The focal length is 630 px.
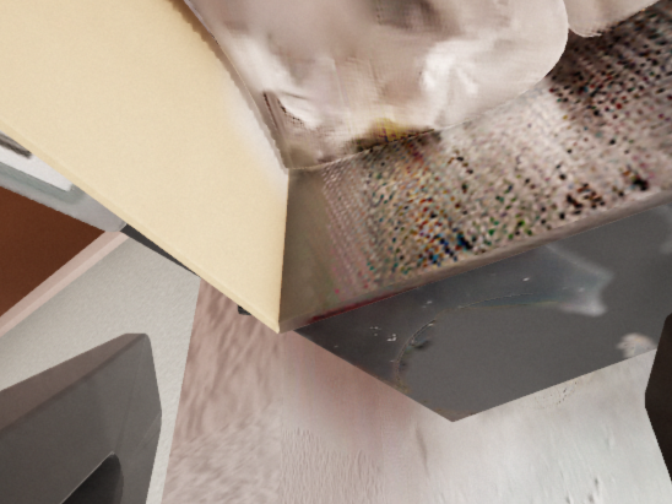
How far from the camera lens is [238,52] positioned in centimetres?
17.4

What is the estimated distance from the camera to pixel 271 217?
17.3 centimetres

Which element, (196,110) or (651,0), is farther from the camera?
(196,110)

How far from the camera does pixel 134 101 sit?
5.56 inches

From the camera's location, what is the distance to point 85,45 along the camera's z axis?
0.440 ft

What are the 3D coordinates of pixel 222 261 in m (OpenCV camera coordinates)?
(-0.026, 0.002, 0.147)

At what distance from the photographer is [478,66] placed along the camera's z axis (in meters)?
0.15

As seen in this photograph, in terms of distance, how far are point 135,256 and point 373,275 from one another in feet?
3.96

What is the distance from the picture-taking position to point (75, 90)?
0.415ft

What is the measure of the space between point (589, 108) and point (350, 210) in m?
0.06

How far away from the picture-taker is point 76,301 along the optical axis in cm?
139.4

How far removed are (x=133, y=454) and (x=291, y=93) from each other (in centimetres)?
12.2

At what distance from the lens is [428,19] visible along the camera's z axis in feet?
0.50

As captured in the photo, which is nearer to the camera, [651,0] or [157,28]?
[651,0]

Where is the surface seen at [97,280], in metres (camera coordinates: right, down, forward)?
(-0.518, 0.061, 1.368)

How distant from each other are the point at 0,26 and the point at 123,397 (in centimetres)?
8.5

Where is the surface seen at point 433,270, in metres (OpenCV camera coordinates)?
(0.022, 0.004, 0.140)

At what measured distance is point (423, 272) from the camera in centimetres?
14.1

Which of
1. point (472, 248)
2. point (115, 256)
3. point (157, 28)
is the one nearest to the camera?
point (472, 248)

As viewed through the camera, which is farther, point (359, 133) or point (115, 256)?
point (115, 256)

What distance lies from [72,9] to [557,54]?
0.357ft

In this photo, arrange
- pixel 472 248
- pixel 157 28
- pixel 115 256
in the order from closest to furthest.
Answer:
pixel 472 248
pixel 157 28
pixel 115 256

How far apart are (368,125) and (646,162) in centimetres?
7.2
